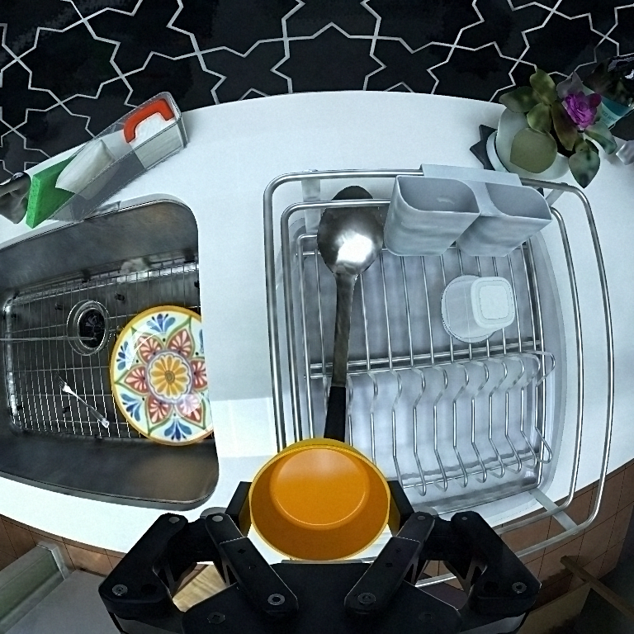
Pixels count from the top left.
Question: Please report the distance between the lens and the serving spoon @ (343, 236). I need it in millimeters. Return JSON.
Answer: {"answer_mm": 327}

Question: quick q: the translucent plastic cup @ (461, 305) under 150mm from the cam? Return JSON.
Answer: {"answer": false}

Question: Find the depth of the potted plant @ (544, 148). I need it in millimeters. Return JSON.
Answer: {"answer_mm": 254}

Question: From this vantage point, how far off is the clear sponge caddy @ (153, 156), in millimeters? Return JSON.
Answer: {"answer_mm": 346}

Question: Let me check the distance from the potted plant @ (544, 148) to the clear sponge caddy @ (153, 156). I need it in millimeters. Return JSON.
Answer: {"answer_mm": 469}

Question: depth of the grey utensil holder @ (440, 202) relative to the point at (484, 615), how much more
I need it in millimeters. Return JSON.
Answer: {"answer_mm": 211}

